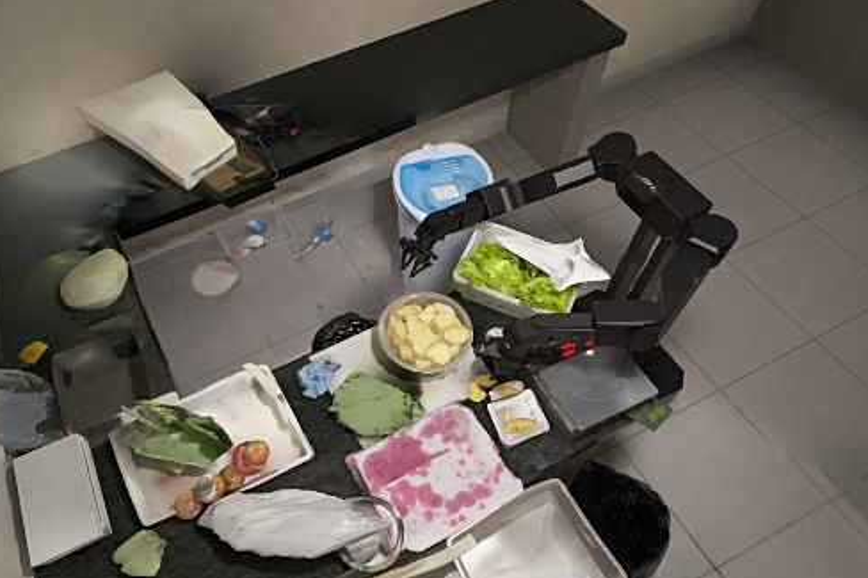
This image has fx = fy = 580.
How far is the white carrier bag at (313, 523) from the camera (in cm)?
162.5
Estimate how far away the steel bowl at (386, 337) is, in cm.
185.6
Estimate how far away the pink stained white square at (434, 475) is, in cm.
173.5
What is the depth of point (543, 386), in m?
1.746
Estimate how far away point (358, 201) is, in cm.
363.8
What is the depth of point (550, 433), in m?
1.756
